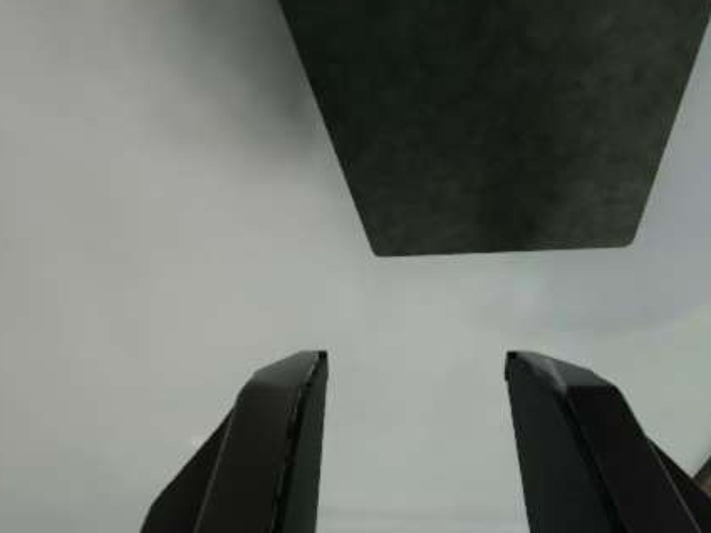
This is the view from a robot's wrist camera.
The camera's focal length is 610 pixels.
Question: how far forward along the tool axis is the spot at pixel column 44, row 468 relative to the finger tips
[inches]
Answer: 3.7 inches

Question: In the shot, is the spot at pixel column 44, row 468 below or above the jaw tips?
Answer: below

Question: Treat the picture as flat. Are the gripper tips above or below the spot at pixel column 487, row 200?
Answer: below

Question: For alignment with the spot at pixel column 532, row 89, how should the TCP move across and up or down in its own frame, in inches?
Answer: 0.7 inches right and 1.8 inches up

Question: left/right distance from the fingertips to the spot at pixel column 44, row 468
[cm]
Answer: 14.5 centimetres left

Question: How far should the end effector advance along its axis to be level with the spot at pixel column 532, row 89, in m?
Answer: 0.006 metres

